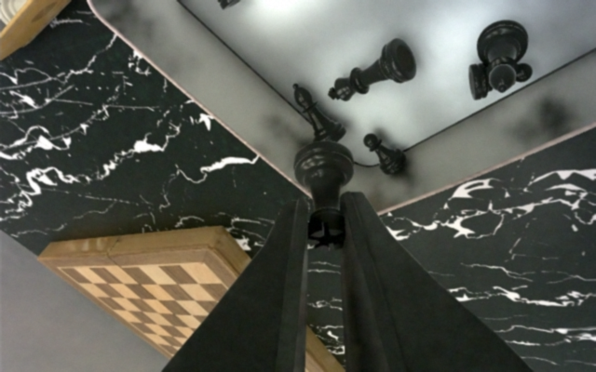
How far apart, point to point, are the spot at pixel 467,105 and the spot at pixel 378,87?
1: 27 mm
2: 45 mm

2

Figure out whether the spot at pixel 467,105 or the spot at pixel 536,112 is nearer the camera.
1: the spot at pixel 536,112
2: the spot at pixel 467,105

1

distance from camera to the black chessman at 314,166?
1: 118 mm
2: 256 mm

1

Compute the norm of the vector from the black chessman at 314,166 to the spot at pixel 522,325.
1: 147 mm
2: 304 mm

2

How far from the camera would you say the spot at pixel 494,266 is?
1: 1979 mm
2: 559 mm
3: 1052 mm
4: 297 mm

4

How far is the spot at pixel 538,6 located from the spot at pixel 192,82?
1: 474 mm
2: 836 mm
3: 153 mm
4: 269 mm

3

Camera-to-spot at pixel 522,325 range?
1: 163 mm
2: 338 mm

2

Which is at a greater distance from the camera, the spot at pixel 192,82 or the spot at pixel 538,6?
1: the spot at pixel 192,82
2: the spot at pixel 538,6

1

